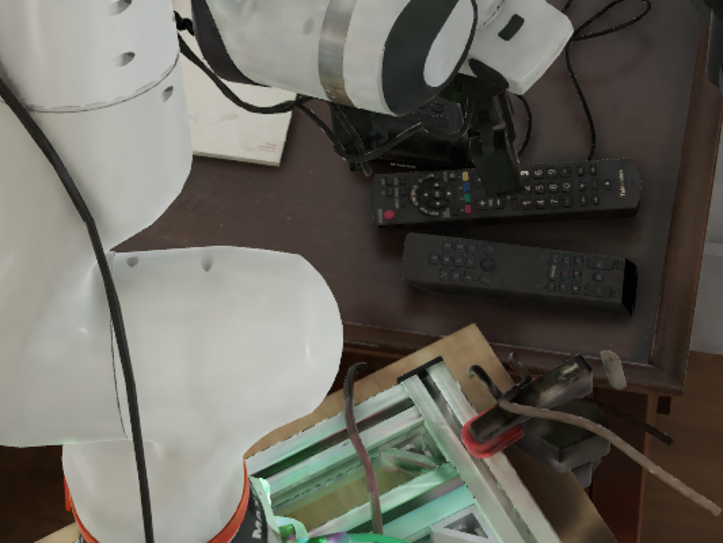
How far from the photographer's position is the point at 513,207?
2.12 meters

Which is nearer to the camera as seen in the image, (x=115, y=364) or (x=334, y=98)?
(x=115, y=364)

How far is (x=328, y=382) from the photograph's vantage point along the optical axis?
156.3 centimetres

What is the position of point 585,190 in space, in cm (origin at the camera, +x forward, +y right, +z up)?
(212.6, 17.6, 6.4)

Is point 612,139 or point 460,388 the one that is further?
point 612,139

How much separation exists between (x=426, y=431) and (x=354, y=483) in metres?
0.07

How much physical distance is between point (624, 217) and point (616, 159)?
0.05m

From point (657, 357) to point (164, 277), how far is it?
617 mm

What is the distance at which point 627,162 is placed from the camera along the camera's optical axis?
2.14 metres

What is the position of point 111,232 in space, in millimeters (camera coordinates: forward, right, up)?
(1470, -136, 21)

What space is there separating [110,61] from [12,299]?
0.16 metres

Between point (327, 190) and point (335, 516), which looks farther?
point (327, 190)

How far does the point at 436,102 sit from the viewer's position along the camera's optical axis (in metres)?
2.16

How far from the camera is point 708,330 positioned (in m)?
2.80

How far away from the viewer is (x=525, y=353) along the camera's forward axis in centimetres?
205.6

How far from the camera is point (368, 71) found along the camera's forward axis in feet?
5.81

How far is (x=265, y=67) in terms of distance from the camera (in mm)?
1813
